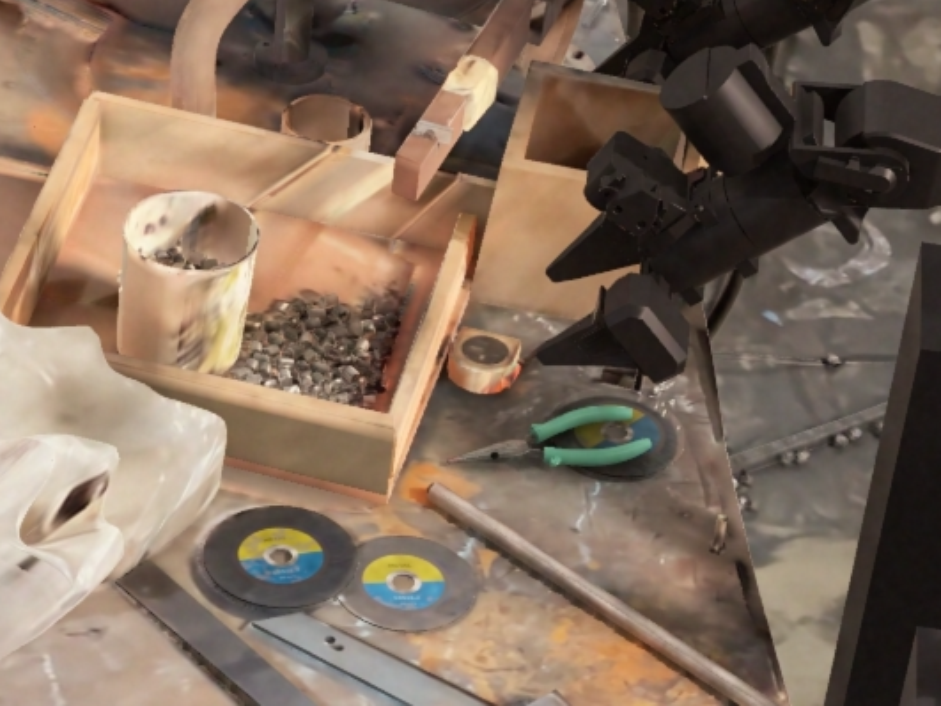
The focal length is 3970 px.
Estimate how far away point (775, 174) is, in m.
2.45
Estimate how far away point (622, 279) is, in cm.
245.8
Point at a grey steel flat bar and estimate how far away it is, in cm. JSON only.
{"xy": [373, 660], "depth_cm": 268.0}
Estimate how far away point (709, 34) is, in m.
3.10
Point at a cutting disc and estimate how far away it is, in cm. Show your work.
Location: (321, 552)
Endpoints: (203, 556), (357, 556)
Apparent size = 357 − 203 = 154 px
True size ≈ 10.7 cm
Depth = focal length × true size / apparent size = 3970 × 10.7 / 154 = 275.8 cm
